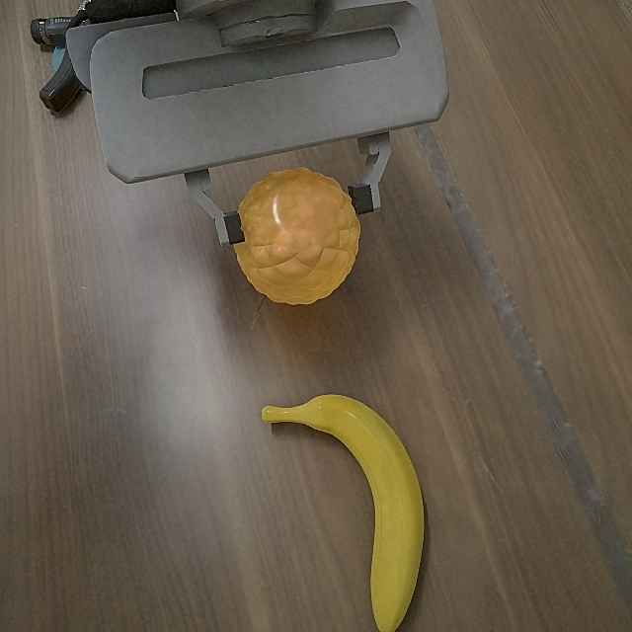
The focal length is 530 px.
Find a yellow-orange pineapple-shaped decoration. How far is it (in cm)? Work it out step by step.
Position in the image: (296, 221)
Opposite edges: (291, 304), (303, 167)
Span in pixels = √((303 − 291)² + (304 − 167)²) = 138 px
Actual span ≈ 9.0 cm
Depth = focal length × actual span / span in pixels = 530 × 9.0 / 138 = 34.6 cm
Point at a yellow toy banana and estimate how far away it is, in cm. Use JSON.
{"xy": [376, 449], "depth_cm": 37.7}
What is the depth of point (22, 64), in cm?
53.0
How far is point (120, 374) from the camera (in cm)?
42.7
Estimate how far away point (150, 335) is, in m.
0.439
